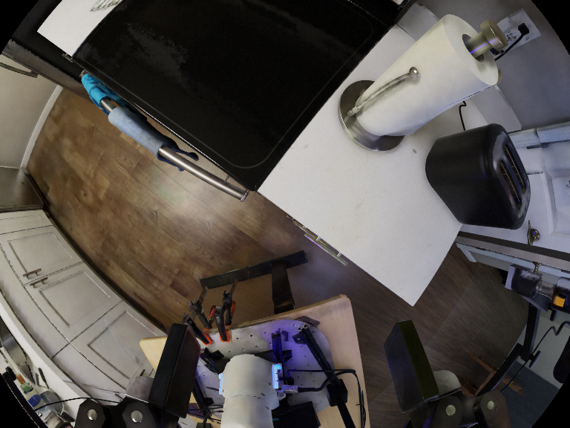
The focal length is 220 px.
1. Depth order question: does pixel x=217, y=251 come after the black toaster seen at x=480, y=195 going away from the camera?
Yep.
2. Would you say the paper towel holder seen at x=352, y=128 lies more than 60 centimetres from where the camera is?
Nope.
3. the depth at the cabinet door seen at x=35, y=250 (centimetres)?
The cabinet door seen at x=35, y=250 sits about 78 centimetres away.
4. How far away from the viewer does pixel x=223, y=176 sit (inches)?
Depth: 51 inches.
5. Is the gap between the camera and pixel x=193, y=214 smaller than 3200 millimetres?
Yep.
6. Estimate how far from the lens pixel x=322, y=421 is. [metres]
Roughly 0.60 metres.
